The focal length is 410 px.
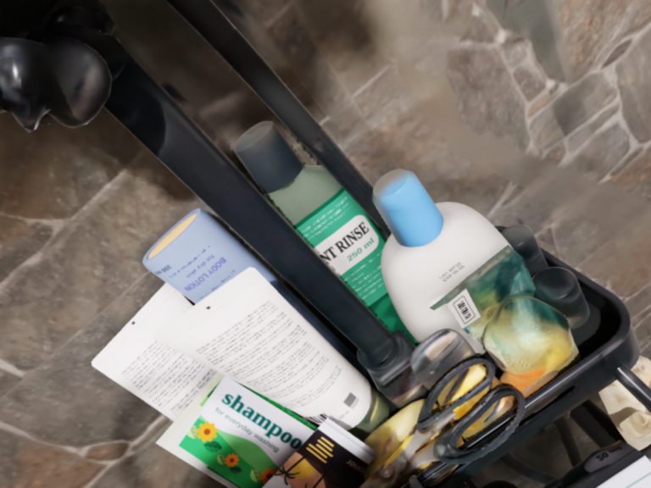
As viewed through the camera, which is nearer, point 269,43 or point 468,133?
point 269,43

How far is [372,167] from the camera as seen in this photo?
12.15 inches

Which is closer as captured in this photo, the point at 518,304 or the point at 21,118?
the point at 21,118

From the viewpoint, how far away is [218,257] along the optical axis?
0.896ft

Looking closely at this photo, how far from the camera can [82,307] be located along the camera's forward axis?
28.7 centimetres

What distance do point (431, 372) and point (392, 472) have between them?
2.81 inches

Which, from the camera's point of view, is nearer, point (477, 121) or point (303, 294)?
point (303, 294)

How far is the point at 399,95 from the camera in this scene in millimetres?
289

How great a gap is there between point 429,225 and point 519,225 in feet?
0.304

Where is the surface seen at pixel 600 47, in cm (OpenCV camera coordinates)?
(21.5, -15.4, 32.2)

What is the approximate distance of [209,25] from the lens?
18.7 centimetres

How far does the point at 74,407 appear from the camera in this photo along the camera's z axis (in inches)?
12.65

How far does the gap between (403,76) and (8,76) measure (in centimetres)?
22.6

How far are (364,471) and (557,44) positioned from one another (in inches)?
13.55

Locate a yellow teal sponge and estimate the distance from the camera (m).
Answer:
(512, 332), 0.259 m

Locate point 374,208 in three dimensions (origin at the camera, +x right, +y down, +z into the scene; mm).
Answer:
(33, -24, 276)

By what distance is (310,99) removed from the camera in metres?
0.272

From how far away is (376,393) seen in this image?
1.091ft
